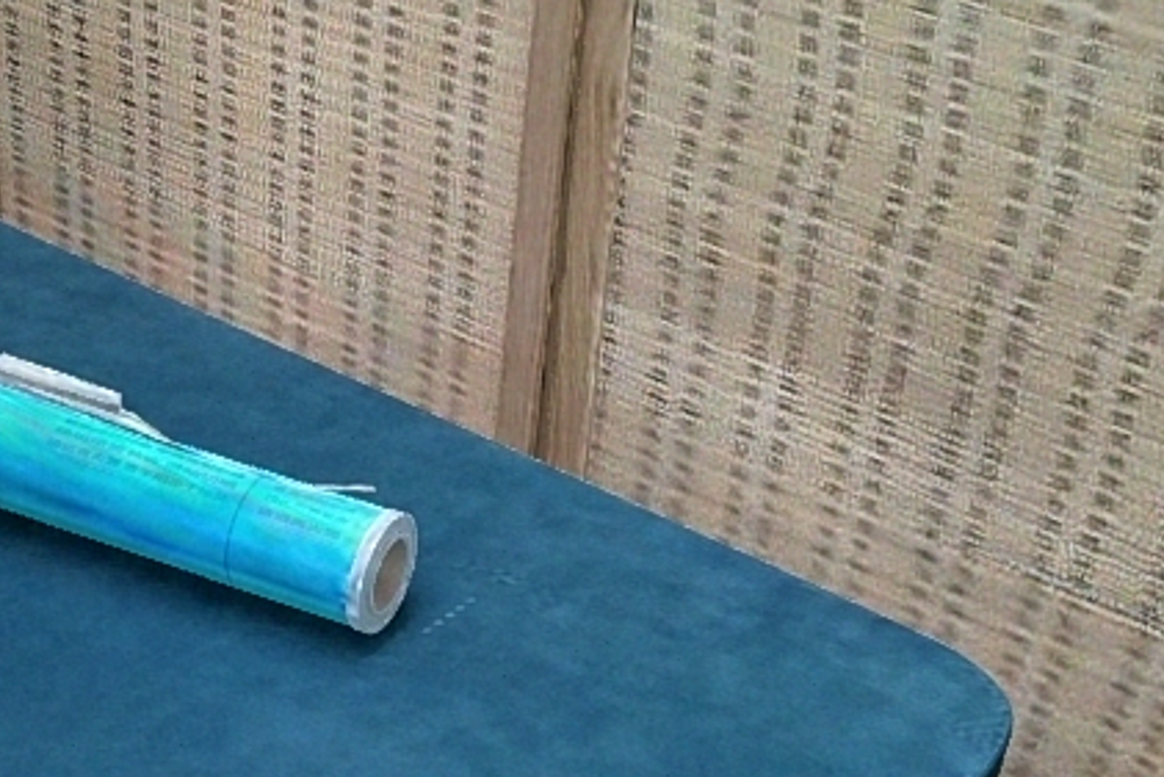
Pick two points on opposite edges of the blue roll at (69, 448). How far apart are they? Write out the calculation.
Actual size: about 5.7 cm
Opposite edges: (44, 522), (91, 384)
Apparent size = sqrt((91 - 44)^2 + (522 - 384)^2) = 146 px
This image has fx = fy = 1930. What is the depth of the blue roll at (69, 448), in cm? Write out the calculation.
Distance from the camera = focal length * actual size / apparent size = 1930 * 5.7 / 146 = 75.3 cm
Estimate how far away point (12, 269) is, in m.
0.93
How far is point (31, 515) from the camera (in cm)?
73.9
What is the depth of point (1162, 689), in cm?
103.0
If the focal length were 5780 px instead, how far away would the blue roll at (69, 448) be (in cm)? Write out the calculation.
Distance from the camera = focal length * actual size / apparent size = 5780 * 5.7 / 146 = 225.7 cm
